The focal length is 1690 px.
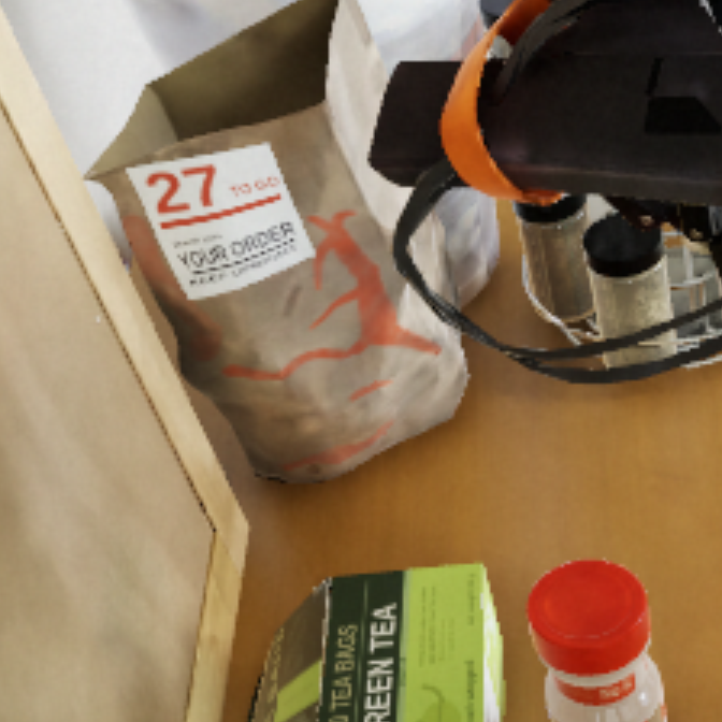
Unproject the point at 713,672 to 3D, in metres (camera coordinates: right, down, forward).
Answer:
(0.179, 0.158, 0.854)

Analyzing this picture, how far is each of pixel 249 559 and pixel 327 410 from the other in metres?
0.105

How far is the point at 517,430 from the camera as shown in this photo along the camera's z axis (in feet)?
3.341

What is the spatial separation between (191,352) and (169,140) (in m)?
0.113

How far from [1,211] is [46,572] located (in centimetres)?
16.0

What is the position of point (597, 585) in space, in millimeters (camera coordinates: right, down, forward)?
(105, 99, 745)

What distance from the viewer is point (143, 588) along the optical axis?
2.714 ft

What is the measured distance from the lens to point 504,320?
3.602ft

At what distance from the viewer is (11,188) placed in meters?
0.763

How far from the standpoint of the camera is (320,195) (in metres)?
0.855

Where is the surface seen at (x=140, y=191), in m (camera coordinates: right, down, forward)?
(-0.110, -0.083, 0.846)

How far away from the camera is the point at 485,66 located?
1.665ft

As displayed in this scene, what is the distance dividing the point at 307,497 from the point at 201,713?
0.186 m

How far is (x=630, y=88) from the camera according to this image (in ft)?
1.561

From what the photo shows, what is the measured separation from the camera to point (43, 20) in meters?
1.222

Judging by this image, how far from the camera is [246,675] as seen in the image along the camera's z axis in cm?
91.7
